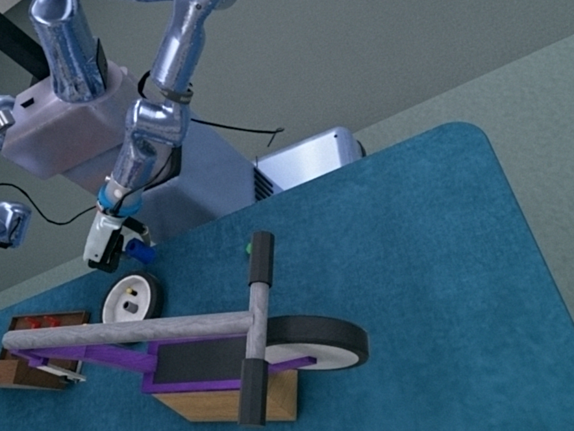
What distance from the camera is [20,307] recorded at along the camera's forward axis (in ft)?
3.86

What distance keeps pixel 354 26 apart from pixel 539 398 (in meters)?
1.89

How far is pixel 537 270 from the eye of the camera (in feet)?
2.28

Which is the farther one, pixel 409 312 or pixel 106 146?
pixel 106 146

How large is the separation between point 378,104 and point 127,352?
150.4 cm

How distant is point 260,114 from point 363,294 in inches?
63.13

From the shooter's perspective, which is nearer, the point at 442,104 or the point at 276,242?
the point at 276,242

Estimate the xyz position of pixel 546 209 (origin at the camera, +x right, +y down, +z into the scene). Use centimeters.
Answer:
(72.0, -1.8, 153.5)

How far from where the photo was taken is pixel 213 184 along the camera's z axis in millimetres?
1212

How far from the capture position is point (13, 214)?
3.323ft

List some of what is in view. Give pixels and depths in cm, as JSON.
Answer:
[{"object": "purple toy vehicle", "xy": [249, 382], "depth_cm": 51.6}, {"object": "blue hollow cylinder", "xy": [145, 254], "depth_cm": 98.3}]

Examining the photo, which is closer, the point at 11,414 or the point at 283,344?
the point at 283,344

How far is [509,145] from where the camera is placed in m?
1.67

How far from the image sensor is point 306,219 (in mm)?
901

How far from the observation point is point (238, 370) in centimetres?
68.8

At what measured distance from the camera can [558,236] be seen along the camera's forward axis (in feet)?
4.88

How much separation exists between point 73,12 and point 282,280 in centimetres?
53.0

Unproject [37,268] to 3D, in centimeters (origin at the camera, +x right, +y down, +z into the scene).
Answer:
(-124.1, 26.6, 257.0)
